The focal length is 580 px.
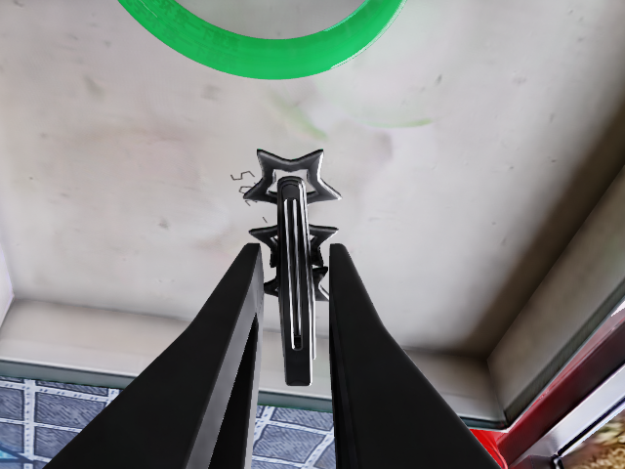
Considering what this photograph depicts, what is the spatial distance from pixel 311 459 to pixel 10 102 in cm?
26.1

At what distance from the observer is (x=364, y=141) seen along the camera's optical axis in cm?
18.2

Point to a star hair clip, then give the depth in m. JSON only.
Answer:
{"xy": [296, 340], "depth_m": 0.140}

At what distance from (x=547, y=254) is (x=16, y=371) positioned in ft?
0.665

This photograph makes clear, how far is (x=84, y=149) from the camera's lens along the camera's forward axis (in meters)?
0.185

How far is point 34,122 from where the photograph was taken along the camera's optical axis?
0.178 m

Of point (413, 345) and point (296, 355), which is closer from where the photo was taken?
point (296, 355)

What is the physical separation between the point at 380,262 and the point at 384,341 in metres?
0.132

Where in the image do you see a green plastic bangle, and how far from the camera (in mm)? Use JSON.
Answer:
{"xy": [197, 48], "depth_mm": 144}

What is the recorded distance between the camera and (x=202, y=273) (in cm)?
22.6

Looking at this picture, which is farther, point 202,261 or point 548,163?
point 202,261

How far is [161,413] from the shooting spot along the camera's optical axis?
7.5cm

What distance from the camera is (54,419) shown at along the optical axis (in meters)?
0.314

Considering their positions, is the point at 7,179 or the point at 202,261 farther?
the point at 202,261

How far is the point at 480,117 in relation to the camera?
17.5 centimetres

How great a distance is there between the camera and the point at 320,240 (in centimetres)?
12.1

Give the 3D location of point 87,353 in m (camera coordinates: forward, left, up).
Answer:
(0.228, 0.088, -0.046)

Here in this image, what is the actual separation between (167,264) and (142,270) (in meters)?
0.011

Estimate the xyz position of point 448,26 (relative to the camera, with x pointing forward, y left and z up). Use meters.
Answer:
(0.156, -0.037, 0.056)
